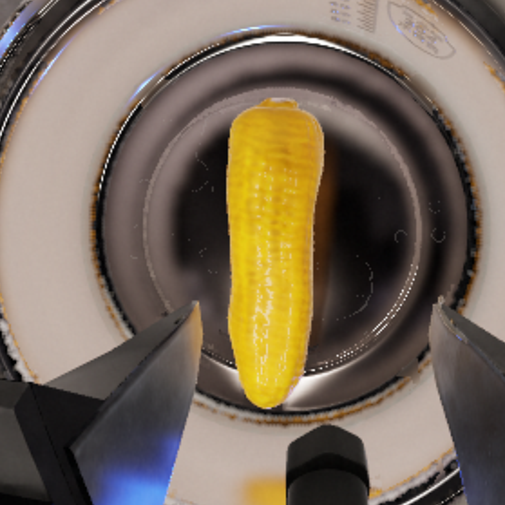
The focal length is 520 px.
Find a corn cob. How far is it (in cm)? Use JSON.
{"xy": [268, 207], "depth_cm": 19.4}
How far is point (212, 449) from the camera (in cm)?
22.1
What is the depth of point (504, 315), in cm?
18.8
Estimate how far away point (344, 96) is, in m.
0.227
